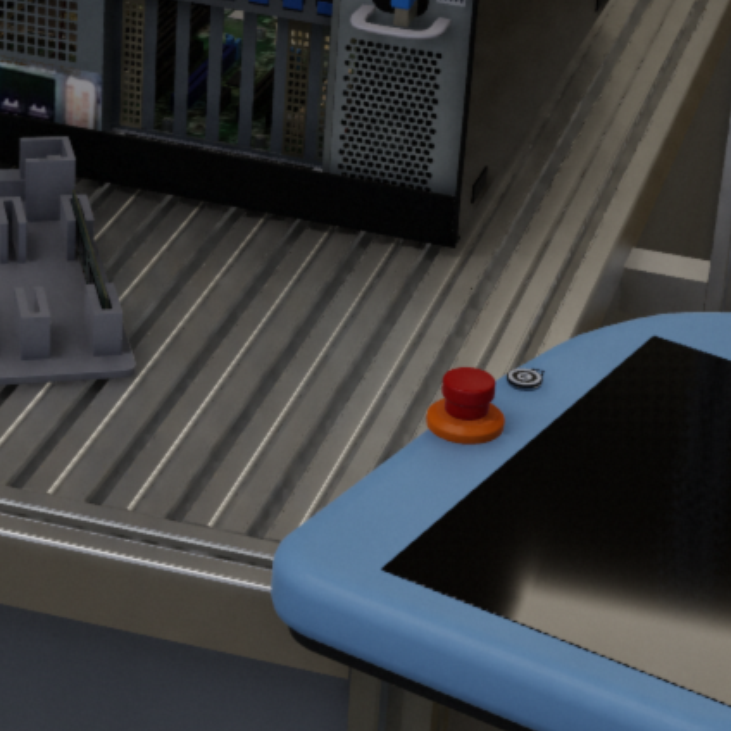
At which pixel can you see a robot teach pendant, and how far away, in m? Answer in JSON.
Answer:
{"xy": [716, 540], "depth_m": 1.127}

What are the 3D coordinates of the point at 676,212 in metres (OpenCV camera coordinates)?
(0.240, -0.117, 1.947)

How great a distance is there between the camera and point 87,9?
1476mm

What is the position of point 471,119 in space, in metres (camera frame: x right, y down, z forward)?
(0.060, -0.139, 1.431)

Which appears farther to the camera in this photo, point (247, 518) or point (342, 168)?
point (342, 168)

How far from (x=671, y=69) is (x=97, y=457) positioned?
68.6 cm

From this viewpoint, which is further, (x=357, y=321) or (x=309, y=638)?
(x=357, y=321)

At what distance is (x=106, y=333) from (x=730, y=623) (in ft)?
1.307

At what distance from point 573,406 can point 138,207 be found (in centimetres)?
37.4

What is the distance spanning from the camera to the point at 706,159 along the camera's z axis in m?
2.093

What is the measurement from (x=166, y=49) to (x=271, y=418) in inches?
16.33

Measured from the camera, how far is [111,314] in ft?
4.304

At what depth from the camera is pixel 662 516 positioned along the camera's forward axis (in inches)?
44.94

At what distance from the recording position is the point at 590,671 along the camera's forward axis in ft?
3.392

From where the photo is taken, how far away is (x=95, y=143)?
59.04 inches

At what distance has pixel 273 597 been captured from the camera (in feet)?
3.626

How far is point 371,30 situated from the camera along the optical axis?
138.5cm

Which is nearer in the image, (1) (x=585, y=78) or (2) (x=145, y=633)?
(2) (x=145, y=633)
